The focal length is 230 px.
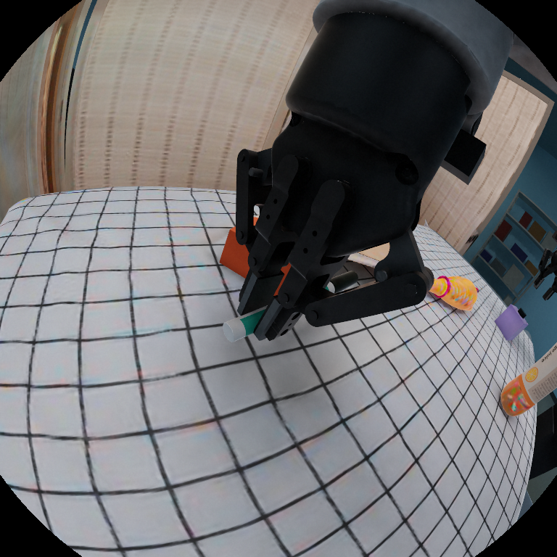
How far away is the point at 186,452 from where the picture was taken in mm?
110

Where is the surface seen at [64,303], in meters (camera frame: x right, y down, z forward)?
(-0.184, 0.022, 0.143)

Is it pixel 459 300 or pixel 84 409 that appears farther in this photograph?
pixel 459 300

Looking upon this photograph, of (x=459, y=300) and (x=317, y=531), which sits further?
(x=459, y=300)

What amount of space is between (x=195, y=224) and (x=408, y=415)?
33.4 centimetres

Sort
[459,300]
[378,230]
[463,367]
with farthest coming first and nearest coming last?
[459,300], [463,367], [378,230]

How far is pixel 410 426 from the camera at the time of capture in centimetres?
17.0

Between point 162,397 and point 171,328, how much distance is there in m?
0.059

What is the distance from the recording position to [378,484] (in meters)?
0.121

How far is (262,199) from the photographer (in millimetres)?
137

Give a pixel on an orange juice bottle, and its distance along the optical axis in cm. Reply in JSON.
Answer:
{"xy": [513, 404], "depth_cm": 19.5}

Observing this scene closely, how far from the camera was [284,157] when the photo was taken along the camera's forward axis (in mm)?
96

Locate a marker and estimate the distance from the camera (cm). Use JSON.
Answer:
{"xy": [246, 326], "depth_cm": 14.3}

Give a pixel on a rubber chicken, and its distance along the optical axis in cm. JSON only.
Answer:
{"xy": [463, 289], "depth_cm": 34.9}

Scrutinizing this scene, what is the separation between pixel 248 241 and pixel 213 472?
0.147 metres

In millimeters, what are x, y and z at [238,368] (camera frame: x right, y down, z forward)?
(-30, 69, 170)

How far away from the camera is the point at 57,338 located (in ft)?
0.396

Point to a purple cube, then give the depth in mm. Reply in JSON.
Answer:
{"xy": [510, 330], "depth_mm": 394}

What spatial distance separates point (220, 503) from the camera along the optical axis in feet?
0.300

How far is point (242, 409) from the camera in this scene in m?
0.146

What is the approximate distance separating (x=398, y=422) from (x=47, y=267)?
0.374m
